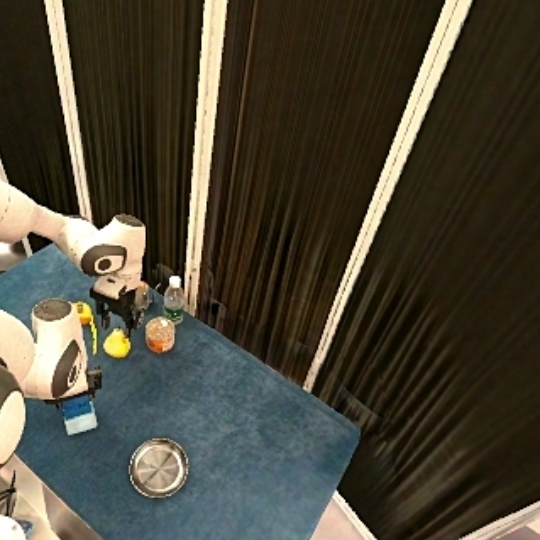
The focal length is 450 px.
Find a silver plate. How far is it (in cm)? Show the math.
Position in the image: (158, 464)
Opposite edges: (128, 468), (187, 468)
Apparent size = 187 - 128 = 59 px
True size ≈ 13.9 cm
Distance = focal length · true size / apparent size = 450 · 13.9 / 59 = 106.0 cm
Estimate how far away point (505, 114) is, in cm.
67.6
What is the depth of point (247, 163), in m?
1.119
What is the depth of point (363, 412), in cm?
129.0
